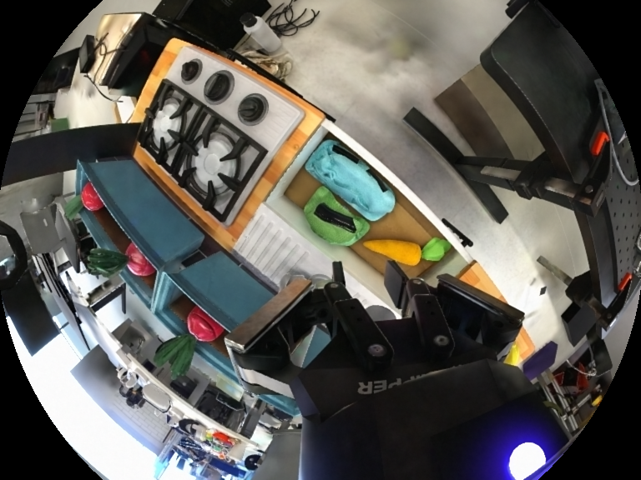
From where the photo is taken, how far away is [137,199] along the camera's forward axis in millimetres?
255

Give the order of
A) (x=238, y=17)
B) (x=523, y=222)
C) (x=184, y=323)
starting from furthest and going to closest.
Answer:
(x=523, y=222) > (x=238, y=17) > (x=184, y=323)

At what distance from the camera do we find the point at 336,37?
25.14 inches

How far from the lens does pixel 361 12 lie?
0.570m

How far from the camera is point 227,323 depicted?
0.744ft

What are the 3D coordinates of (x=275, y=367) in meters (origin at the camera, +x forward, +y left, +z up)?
(0.072, 0.016, -0.047)

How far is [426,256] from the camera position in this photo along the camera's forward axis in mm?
380

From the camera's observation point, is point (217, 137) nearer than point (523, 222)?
Yes

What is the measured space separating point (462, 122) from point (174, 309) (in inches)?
37.81

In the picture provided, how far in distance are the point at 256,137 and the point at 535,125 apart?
0.344 m

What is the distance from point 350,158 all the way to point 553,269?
1.590 ft

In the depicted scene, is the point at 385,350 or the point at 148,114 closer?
the point at 385,350

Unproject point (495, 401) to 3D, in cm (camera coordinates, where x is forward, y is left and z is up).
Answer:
(2.4, -3.2, -3.0)

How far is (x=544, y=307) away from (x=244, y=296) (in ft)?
5.376

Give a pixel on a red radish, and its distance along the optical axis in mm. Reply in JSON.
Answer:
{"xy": [181, 353], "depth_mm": 210}

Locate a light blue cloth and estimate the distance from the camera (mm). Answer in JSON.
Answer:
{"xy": [338, 170], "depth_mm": 356}

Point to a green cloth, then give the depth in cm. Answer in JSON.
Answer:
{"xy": [326, 223], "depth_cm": 36.5}

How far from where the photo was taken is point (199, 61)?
9.83 inches

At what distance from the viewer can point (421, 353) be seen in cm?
7.1

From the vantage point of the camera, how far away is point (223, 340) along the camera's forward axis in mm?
286

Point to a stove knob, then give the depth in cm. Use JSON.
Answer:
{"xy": [215, 82], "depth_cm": 24.8}
